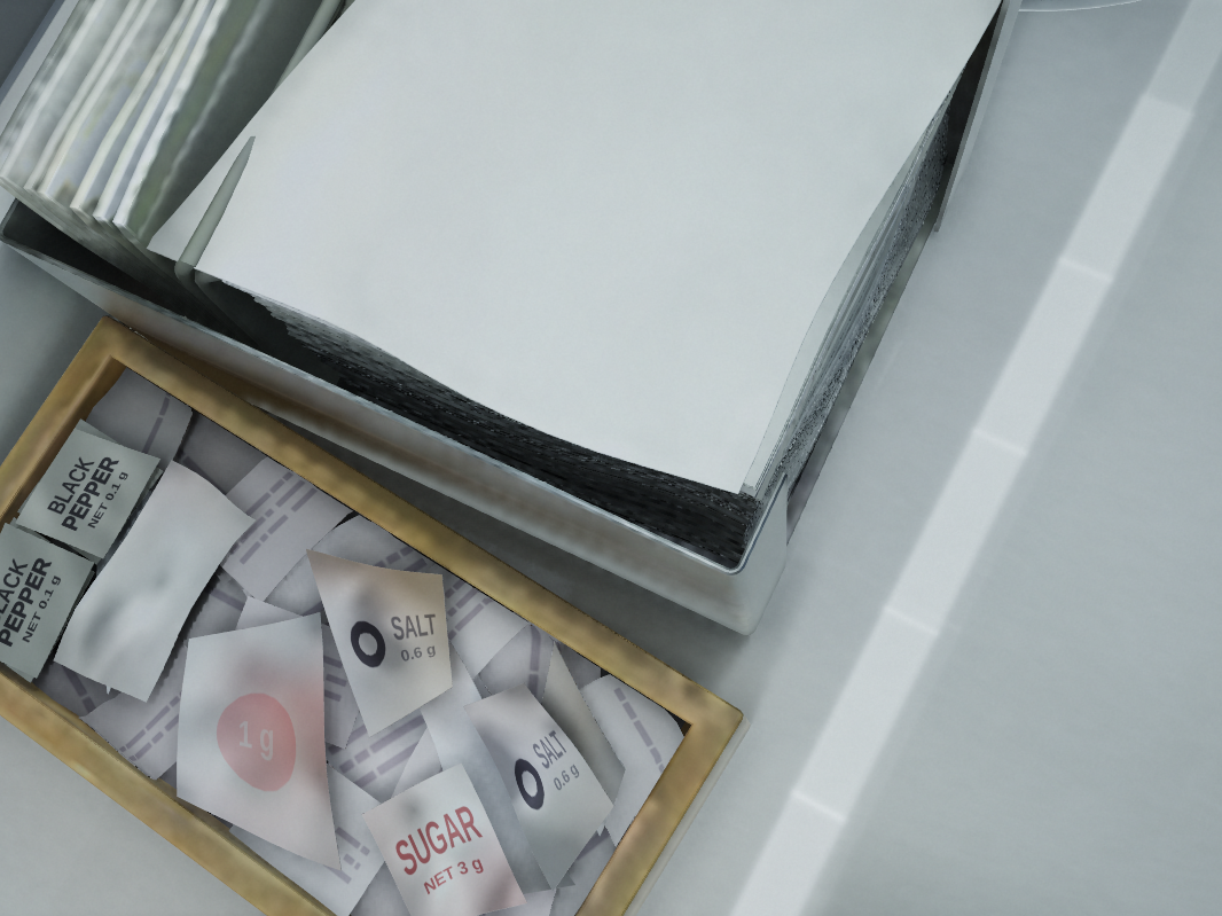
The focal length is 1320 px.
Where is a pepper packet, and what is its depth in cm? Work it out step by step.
Pixel: (108, 495)
Opposite edges: (60, 541), (114, 443)
Size in the image = √((114 - 60)² + (541 - 443)²) = 112 px
Physical size ≈ 2.5 cm
Depth = focal length · physical size / size in the image = 1320 · 2.5 / 112 = 29.5 cm
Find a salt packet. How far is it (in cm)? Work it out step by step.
Pixel: (551, 770)
Opposite edges: (504, 690), (583, 848)
Size in the image = √((583 - 504)² + (848 - 690)²) = 177 px
Physical size ≈ 3.5 cm
Depth = focal length · physical size / size in the image = 1320 · 3.5 / 177 = 26.1 cm
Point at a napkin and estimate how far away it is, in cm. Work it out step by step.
Pixel: (541, 234)
Opposite edges: (341, 16), (849, 252)
Size in the image = √((849 - 341)² + (252 - 16)²) = 560 px
Physical size ≈ 11.3 cm
Depth = focal length · physical size / size in the image = 1320 · 11.3 / 560 = 26.6 cm
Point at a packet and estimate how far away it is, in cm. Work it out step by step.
Pixel: (274, 693)
Opposite edges: (242, 629), (259, 836)
Size in the image = √((259 - 242)² + (836 - 629)²) = 208 px
Physical size ≈ 4.4 cm
Depth = focal length · physical size / size in the image = 1320 · 4.4 / 208 = 27.9 cm
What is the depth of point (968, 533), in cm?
32.8
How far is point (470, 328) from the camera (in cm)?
24.9
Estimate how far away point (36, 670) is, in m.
0.29
